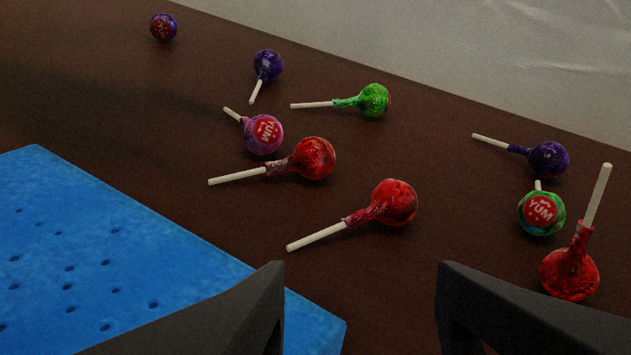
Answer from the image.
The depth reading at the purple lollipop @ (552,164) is 36.5 cm.
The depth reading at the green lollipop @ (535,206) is 30.0 cm.
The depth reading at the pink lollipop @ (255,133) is 33.3 cm.
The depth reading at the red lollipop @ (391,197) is 28.4 cm.
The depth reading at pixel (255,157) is 34.6 cm.
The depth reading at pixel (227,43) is 54.5 cm.
